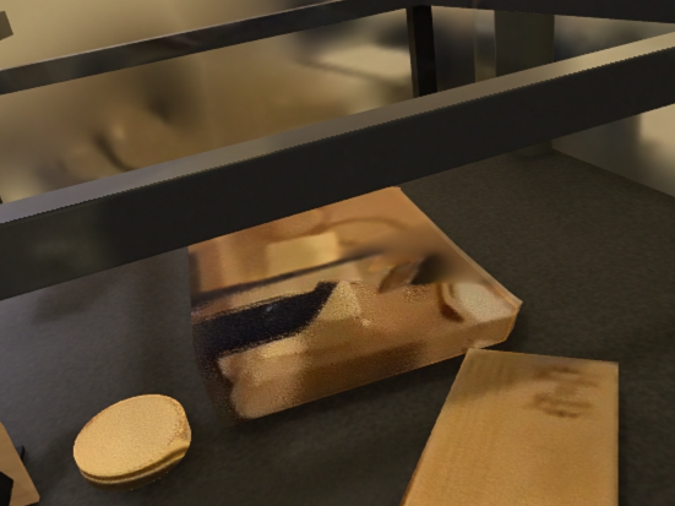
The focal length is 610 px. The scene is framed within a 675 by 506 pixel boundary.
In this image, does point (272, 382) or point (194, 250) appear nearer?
point (272, 382)

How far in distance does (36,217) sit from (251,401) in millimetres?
215

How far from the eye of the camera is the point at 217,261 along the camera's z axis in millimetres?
491

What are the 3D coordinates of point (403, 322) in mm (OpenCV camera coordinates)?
(41, 43, 377)

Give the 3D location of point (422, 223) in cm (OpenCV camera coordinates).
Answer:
(6.6, -2.3, 48.1)

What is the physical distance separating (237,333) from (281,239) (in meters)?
0.127

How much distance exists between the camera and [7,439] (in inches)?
11.69

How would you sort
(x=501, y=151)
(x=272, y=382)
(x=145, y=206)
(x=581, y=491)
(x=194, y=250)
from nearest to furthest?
(x=145, y=206) → (x=501, y=151) → (x=581, y=491) → (x=272, y=382) → (x=194, y=250)

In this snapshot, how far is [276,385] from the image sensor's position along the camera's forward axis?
0.351m

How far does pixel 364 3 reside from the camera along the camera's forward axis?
0.629 metres

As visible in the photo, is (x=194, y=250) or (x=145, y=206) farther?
(x=194, y=250)

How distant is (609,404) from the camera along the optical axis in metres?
0.277

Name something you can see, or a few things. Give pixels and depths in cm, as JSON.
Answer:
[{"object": "round tan disc", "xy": [129, 458], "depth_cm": 31.4}]

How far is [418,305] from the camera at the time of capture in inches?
15.26

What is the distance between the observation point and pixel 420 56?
681 mm

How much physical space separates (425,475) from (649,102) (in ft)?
0.534

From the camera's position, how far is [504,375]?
12.05 inches

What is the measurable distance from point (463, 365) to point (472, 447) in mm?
62
